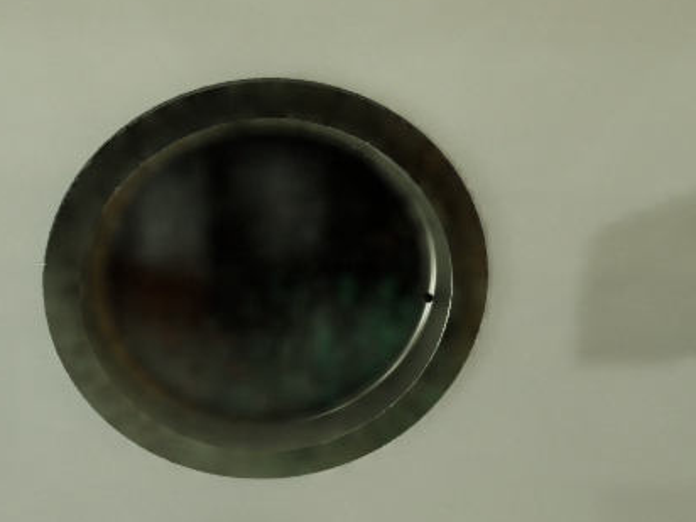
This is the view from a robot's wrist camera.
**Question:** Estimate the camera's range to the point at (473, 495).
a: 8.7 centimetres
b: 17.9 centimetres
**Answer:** b

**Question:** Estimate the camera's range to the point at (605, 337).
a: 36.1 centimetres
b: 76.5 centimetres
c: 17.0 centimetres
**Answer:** c

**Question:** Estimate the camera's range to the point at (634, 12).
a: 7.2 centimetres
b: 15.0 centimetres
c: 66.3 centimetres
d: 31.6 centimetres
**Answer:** b

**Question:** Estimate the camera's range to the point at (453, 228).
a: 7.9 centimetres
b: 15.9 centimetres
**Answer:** b

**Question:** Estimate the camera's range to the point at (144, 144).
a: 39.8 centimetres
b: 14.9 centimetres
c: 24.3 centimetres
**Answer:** b

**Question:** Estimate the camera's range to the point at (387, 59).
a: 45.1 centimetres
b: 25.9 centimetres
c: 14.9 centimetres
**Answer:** c

